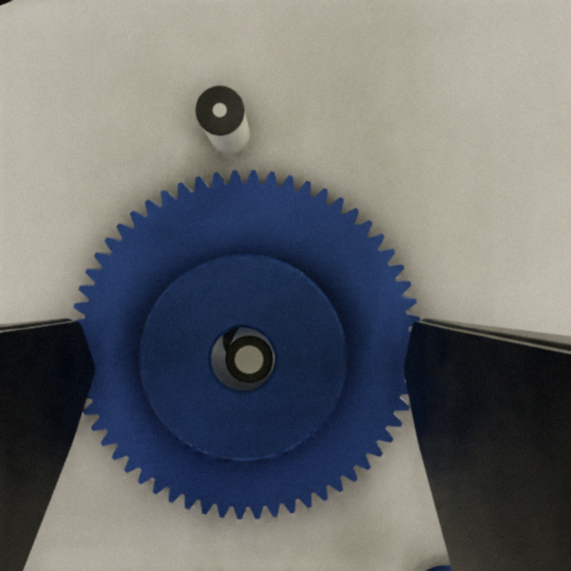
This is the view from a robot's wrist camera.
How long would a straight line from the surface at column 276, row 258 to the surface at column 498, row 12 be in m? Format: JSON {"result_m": 0.063}
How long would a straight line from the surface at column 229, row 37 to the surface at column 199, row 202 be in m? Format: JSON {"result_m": 0.034}
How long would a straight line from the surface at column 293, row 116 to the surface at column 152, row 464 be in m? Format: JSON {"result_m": 0.069}
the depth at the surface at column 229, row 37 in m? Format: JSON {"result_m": 0.108}
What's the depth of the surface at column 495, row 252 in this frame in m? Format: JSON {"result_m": 0.112}
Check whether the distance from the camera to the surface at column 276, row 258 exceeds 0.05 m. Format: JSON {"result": true}
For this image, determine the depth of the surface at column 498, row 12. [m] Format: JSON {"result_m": 0.109}
